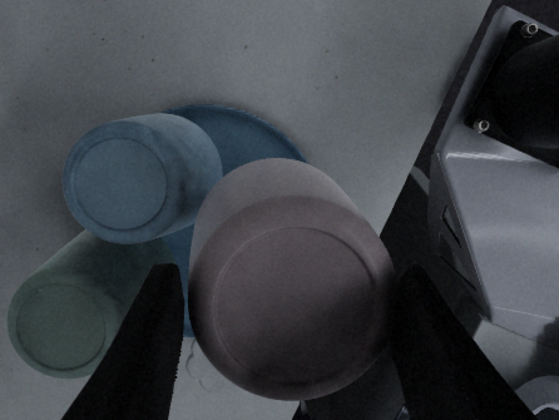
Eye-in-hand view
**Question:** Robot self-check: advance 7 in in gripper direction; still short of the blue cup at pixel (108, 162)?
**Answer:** no

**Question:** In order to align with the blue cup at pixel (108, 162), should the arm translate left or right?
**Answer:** left

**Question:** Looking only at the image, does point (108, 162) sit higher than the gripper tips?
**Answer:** yes

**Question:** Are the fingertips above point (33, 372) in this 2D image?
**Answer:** yes

